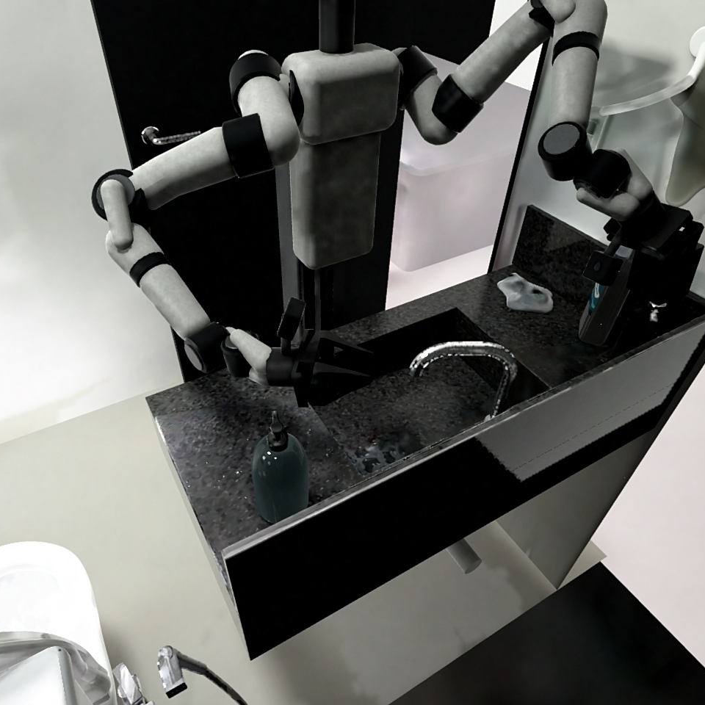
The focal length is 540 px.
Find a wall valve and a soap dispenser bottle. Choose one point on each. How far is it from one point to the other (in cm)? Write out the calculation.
Wall valve: at (131, 692), depth: about 69.4 cm
Soap dispenser bottle: at (281, 499), depth: about 72.2 cm
Gap across the image: about 31.0 cm
Depth gap = 72.2 - 69.4 = 2.8 cm
Straight-line distance = sqrt(gap across the image^2 + depth gap^2) = sqrt(31.0^2 + 2.8^2) = 31.1 cm
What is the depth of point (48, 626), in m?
1.27
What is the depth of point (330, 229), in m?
1.10
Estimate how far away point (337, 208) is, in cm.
108.2
